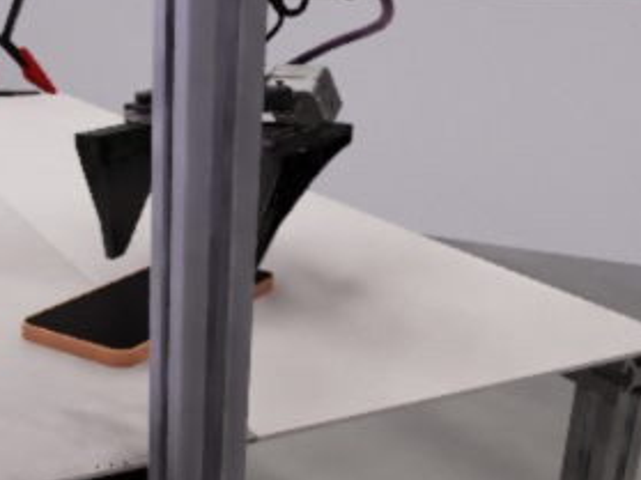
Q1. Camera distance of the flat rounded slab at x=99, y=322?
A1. 0.457 metres

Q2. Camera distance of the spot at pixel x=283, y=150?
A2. 0.471 metres

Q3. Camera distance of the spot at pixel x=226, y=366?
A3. 0.322 metres

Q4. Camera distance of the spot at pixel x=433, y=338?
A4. 0.495 metres

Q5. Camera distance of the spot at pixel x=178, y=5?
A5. 0.283 metres

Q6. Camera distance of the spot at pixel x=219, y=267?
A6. 0.319 metres

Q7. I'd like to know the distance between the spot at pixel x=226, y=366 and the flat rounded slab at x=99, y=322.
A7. 0.158 metres

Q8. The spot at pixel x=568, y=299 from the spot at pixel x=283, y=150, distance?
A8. 0.218 metres

